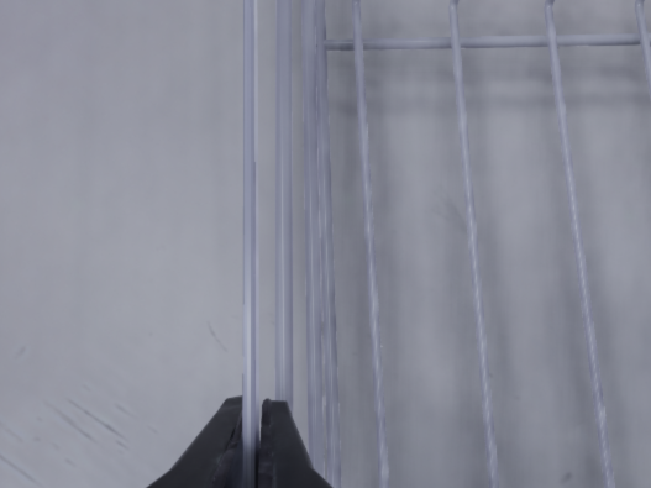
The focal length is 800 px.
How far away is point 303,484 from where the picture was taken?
0.332 ft

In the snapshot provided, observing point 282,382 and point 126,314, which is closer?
point 282,382

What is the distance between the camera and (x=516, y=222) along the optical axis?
0.269m

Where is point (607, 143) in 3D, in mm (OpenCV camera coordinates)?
(98, -35, 279)

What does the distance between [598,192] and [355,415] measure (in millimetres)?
113

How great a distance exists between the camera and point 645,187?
274mm

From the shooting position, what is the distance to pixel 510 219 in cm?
27.0

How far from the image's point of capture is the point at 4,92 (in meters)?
0.282

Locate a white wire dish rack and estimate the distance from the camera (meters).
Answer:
(310, 106), 0.209 meters

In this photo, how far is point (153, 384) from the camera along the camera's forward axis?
0.251 metres

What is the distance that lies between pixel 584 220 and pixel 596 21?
3.07 inches

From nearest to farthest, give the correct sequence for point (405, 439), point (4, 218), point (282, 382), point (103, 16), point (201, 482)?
point (201, 482) < point (282, 382) < point (405, 439) < point (4, 218) < point (103, 16)

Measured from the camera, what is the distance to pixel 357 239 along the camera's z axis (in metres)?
0.267

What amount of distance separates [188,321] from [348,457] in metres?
0.067

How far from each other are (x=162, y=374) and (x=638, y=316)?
15.5 centimetres

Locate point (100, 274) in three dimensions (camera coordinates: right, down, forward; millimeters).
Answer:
(-73, 10, 262)

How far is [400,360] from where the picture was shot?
0.254 metres

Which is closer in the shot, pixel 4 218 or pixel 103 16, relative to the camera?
pixel 4 218
